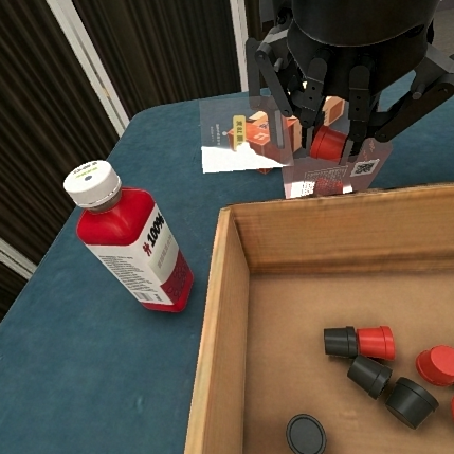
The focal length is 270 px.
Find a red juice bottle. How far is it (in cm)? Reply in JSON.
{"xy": [161, 284], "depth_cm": 27.9}
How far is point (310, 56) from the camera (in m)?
0.179
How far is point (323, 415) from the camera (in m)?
0.237
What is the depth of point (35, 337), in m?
0.356
